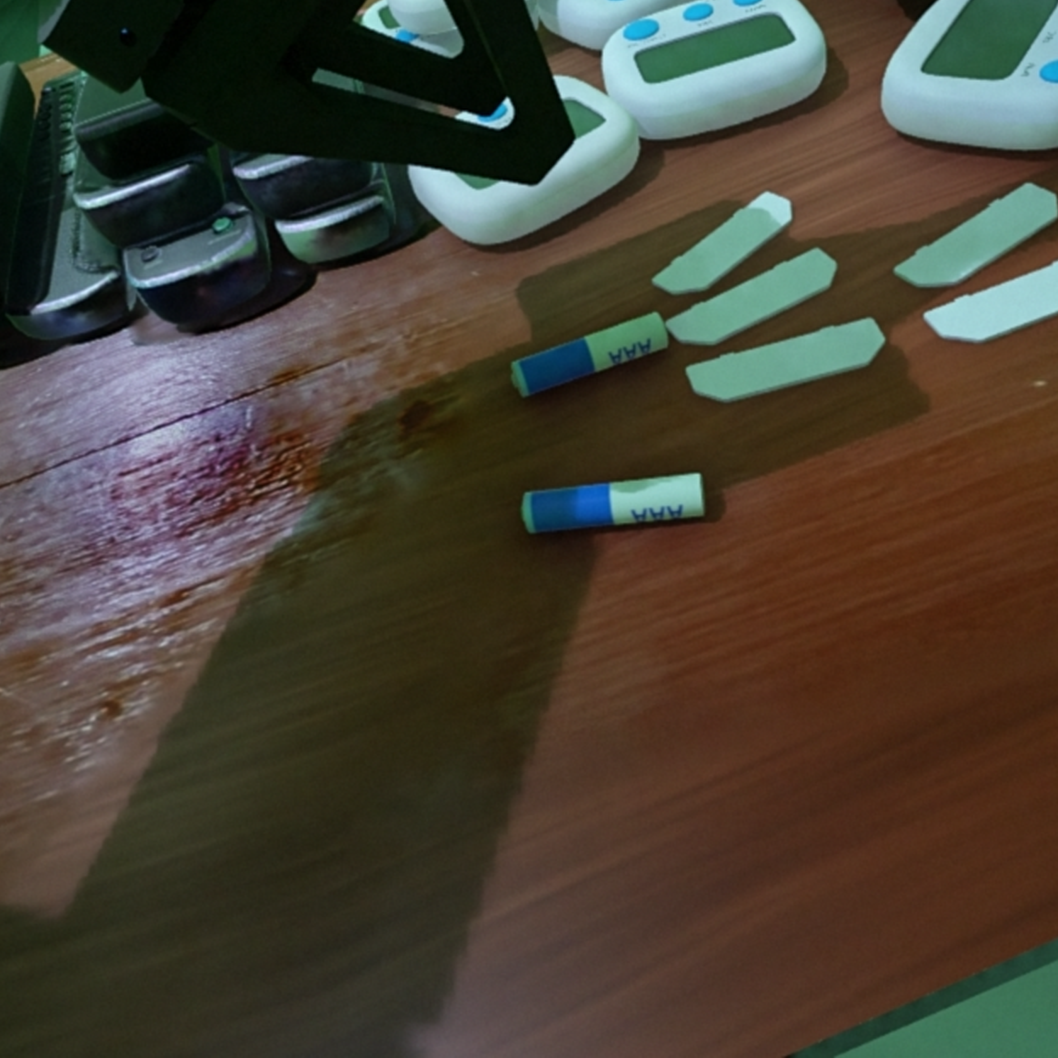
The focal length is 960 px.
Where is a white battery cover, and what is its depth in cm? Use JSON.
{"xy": [807, 359], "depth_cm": 25.9}
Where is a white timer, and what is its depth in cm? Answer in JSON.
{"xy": [688, 73], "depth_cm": 33.1}
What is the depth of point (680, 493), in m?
0.232
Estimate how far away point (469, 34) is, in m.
0.229
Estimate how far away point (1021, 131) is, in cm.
28.2
